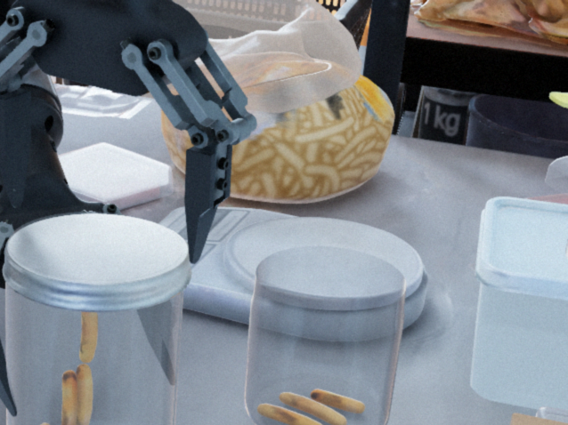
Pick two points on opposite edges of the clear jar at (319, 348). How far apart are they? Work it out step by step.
Real span ≈ 8.6 cm
Opposite edges: (248, 338), (397, 359)
Apparent span = √((397 − 248)² + (359 − 338)²) = 150 px
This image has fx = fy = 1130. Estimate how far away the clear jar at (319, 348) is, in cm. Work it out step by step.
Distance from the camera = focal length × real span ÷ apparent span = 1130 × 8.6 ÷ 150 = 64.8 cm
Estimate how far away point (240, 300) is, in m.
0.784
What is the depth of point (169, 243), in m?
0.578
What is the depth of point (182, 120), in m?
0.493
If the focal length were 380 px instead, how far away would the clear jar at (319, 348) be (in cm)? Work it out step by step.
Distance from the camera = focal length × real span ÷ apparent span = 380 × 8.6 ÷ 150 = 21.8 cm
